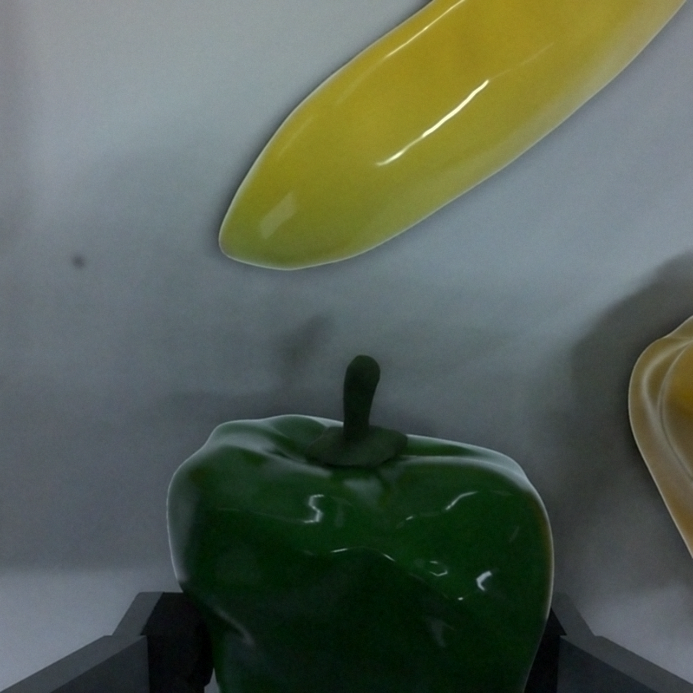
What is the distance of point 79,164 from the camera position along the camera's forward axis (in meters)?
0.147

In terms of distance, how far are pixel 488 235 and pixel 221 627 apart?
0.101m

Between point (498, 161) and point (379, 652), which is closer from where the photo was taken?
point (379, 652)

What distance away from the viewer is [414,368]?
15.4 cm

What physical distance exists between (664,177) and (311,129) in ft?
0.284

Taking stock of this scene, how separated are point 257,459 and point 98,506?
0.073 metres

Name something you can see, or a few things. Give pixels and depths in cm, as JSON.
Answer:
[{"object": "yellow banana", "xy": [385, 132], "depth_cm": 11.4}, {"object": "green pepper", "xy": [342, 586], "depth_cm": 9.7}]

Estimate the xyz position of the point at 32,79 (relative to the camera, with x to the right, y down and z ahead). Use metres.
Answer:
(-0.072, -0.061, 0.145)

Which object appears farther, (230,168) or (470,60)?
(230,168)

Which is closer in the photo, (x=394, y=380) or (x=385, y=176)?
(x=385, y=176)

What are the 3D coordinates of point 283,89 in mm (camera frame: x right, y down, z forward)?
(-14, -59, 145)

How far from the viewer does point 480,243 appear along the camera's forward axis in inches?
5.89

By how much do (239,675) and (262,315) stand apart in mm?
77

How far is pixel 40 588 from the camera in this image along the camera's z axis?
16.2 centimetres

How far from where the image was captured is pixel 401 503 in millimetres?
100

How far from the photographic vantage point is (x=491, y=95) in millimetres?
112

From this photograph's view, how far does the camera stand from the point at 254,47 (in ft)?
0.471

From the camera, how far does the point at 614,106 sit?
0.476ft
